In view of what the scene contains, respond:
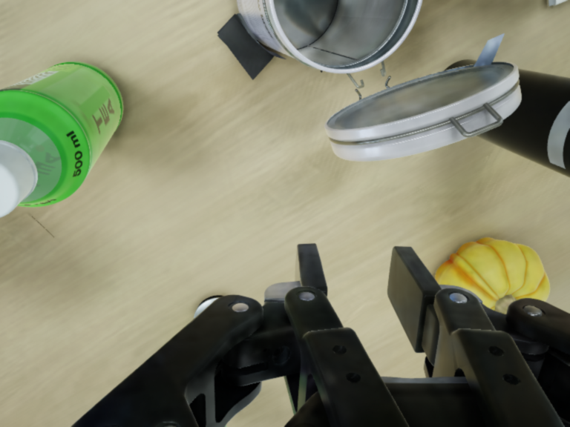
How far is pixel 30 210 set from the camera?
0.409 meters

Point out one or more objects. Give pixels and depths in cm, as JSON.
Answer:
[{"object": "white canister", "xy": [450, 107], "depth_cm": 18.3}]

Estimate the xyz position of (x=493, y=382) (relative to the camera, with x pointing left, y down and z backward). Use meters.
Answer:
(-0.040, 0.032, -0.085)

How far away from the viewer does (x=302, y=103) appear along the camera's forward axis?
418mm

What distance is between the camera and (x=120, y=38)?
0.366 meters

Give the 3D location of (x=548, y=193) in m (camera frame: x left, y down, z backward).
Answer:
(-0.305, -0.024, -0.518)

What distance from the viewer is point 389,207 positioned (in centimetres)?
48.3

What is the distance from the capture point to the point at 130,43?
0.369m

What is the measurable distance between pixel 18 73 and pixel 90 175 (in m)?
0.098

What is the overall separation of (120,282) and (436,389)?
41.5cm

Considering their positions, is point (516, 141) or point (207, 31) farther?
point (207, 31)

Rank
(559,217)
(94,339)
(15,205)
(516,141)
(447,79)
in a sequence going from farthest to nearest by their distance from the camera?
(559,217), (94,339), (516,141), (447,79), (15,205)

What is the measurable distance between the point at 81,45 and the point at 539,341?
0.379m

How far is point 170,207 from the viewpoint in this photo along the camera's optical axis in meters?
0.434

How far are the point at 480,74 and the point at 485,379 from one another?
18.4 cm

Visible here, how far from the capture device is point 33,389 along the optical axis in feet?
1.601

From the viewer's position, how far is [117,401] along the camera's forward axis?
84mm

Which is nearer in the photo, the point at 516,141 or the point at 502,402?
the point at 502,402
